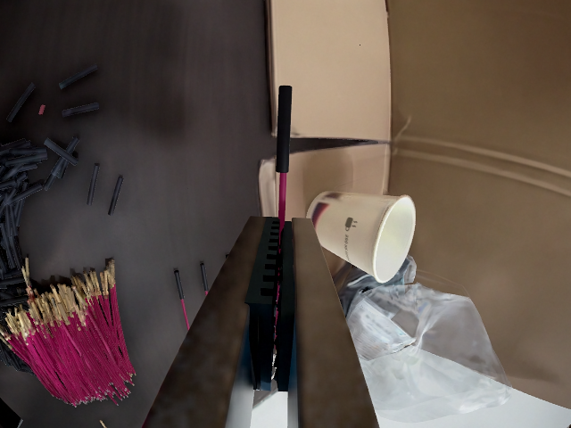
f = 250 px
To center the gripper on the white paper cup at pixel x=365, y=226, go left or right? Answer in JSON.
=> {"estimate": "right"}
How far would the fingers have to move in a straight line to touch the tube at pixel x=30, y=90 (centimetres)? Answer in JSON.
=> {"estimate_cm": 14.8}
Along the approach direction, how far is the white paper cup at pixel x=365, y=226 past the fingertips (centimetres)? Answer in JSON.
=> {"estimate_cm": 10.1}
